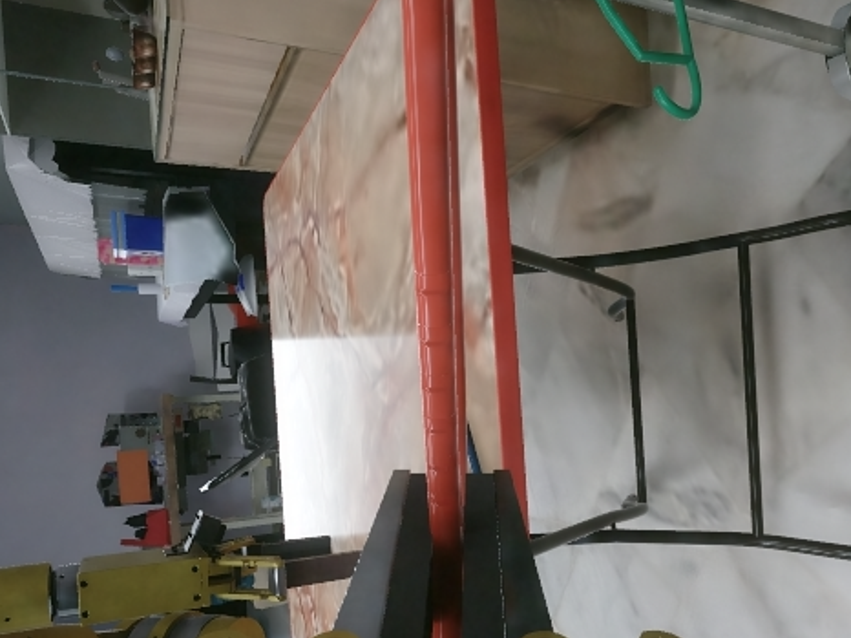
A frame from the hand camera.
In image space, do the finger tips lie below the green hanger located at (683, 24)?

Yes.

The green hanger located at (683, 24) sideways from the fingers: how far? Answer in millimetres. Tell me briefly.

Around 132 millimeters right.

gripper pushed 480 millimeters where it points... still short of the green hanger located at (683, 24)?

No

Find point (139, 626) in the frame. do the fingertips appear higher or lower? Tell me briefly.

In the frame, the fingertips appear higher than point (139, 626).

